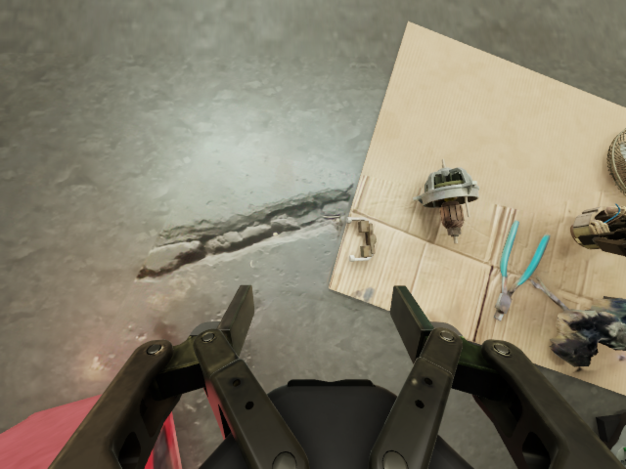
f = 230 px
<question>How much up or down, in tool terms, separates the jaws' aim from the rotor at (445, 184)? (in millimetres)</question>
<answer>Up 15 mm</answer>
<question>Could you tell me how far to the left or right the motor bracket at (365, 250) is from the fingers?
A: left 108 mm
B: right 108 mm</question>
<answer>B</answer>
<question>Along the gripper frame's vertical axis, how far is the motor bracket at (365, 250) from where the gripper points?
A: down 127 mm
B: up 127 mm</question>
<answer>A</answer>
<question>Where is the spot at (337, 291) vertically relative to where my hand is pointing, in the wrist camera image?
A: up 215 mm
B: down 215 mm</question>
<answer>B</answer>
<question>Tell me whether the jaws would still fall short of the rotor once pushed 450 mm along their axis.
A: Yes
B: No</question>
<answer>B</answer>
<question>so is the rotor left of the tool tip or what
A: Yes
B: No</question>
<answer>B</answer>
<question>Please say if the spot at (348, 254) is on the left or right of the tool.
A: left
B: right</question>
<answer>B</answer>
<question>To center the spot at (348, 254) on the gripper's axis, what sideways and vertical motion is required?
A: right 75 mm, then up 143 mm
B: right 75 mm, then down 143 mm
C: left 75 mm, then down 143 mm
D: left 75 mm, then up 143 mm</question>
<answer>B</answer>
